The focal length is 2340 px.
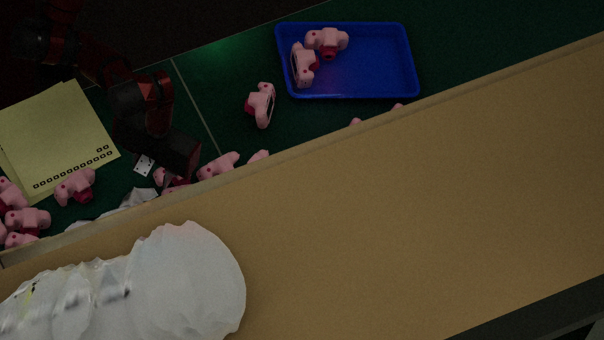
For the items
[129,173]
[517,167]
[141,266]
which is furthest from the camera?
[129,173]

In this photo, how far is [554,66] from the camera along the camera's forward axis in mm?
4107

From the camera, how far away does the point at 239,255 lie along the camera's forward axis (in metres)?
3.873

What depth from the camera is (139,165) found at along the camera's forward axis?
4251 mm

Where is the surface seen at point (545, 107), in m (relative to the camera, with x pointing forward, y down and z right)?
(4.067, -0.108, 0.422)

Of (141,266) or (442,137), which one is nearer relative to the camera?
(141,266)

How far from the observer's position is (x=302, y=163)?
396.2 cm

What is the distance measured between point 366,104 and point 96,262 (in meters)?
0.931

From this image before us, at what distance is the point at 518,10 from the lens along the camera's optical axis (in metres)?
4.704

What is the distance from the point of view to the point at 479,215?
3959 millimetres

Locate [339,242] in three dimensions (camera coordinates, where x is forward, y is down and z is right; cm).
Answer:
(390.5, 12.1, 6.2)

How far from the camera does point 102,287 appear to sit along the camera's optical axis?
12.276 feet

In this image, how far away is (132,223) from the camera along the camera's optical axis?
152.56 inches

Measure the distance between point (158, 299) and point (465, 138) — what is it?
0.657 m

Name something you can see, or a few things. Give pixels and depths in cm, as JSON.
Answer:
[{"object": "yellow paper sheet", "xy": [32, 131], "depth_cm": 444.8}]

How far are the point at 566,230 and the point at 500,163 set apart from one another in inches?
6.39

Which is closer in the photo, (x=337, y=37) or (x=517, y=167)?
(x=517, y=167)

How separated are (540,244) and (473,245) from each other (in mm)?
116
